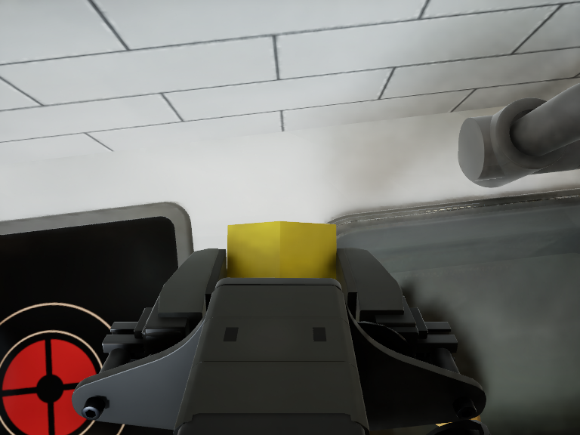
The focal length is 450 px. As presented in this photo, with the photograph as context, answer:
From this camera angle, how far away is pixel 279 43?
0.16m

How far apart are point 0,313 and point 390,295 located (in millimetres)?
226

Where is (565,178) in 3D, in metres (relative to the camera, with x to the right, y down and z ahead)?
(0.156, -0.022, 0.258)

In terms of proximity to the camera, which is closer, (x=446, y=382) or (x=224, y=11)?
(x=446, y=382)

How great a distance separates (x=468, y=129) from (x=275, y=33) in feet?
0.42

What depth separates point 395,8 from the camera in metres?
0.14

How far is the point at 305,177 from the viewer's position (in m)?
0.26

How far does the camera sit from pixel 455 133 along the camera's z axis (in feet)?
0.86

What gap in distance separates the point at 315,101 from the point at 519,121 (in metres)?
0.09

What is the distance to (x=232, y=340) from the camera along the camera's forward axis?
0.08 meters

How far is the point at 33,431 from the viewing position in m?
0.24

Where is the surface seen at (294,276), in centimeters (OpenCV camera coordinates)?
(0.1, 2.0, 15.3)

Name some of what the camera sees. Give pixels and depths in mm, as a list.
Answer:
- tap spout [550, 128]: 183 mm

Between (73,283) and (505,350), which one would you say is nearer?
(73,283)

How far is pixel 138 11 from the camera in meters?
0.13

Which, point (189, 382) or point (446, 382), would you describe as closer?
point (189, 382)

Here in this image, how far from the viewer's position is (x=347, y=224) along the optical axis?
250 mm

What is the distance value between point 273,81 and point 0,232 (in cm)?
18.1
